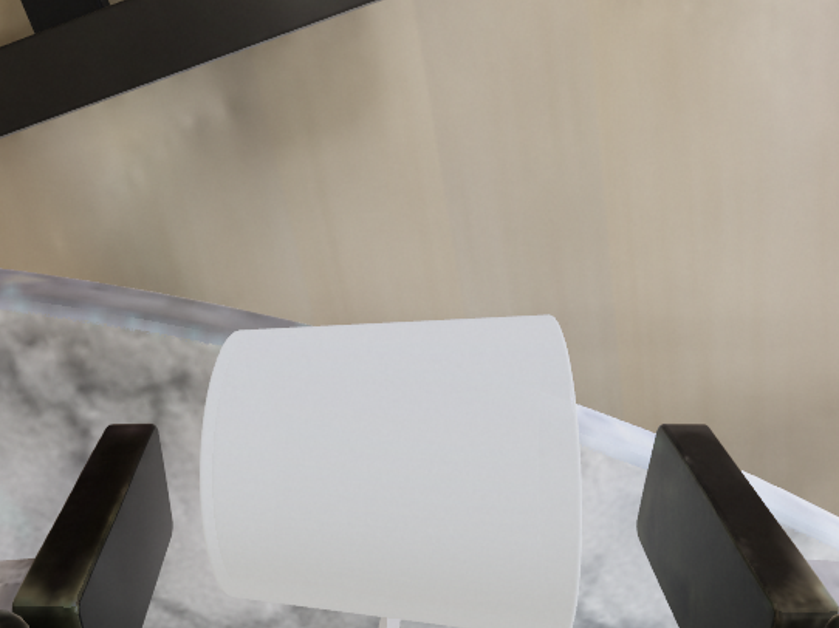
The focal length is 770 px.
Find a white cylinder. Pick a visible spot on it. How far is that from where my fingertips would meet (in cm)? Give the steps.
Where the fingertips would meet: at (400, 444), depth: about 12.5 cm
White cylinder: at (352, 421), depth: about 10.3 cm
Forward = object depth - fingertip depth = 10.3 - 12.5 = -2.2 cm
Right of the fingertips: about -0.8 cm
Down from the fingertips: about -0.5 cm
Straight-line distance = sqrt(forward^2 + right^2 + down^2) = sqrt((-2.2)^2 + (-0.8)^2 + (-0.5)^2) = 2.4 cm
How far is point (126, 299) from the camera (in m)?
0.143
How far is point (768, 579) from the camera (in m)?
0.084
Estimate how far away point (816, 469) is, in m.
0.974
